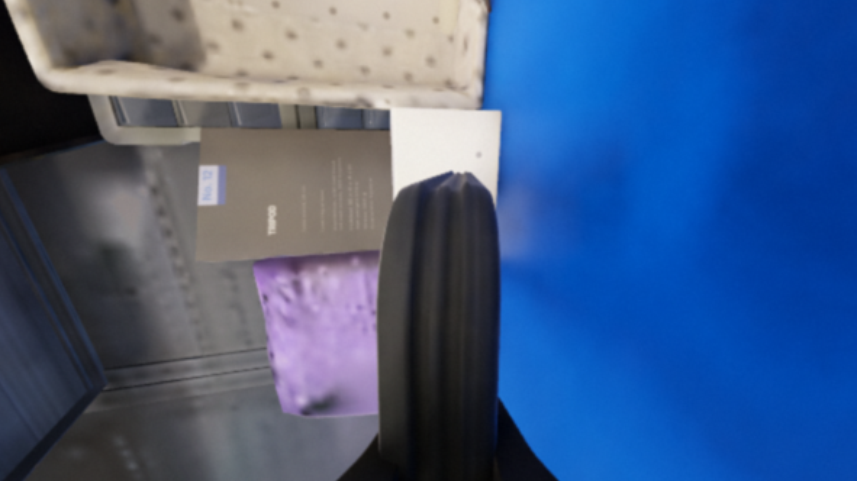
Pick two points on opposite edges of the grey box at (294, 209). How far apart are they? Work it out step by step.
Physical span: about 13.6 cm
Opposite edges: (294, 128), (294, 256)
Span in pixels = 256 - 128 = 128 px
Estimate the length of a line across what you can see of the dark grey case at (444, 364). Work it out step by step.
Physical span: about 2.1 cm
Opposite edges: (377, 364), (498, 364)
Span in pixels = 498 - 377 = 121 px
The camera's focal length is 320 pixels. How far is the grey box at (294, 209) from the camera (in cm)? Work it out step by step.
Distance from the camera = focal length * physical span / span in pixels = 320 * 13.6 / 128 = 34.0 cm
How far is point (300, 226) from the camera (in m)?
0.336
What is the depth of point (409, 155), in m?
0.264
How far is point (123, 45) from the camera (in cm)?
29.4
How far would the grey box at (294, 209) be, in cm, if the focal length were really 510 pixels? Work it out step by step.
Distance from the camera = focal length * physical span / span in pixels = 510 * 13.6 / 128 = 54.2 cm
